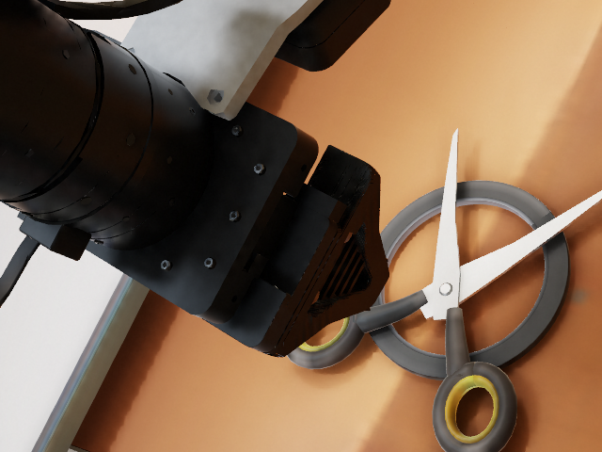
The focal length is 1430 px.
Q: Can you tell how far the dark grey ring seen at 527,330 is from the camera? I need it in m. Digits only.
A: 0.612
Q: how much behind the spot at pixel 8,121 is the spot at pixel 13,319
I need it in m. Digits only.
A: 0.335
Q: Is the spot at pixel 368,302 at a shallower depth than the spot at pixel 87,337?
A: Yep.
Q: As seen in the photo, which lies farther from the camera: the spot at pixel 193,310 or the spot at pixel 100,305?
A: spot at pixel 100,305
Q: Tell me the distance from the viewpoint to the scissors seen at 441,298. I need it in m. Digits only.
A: 0.630
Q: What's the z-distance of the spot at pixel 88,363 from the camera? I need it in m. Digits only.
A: 0.671
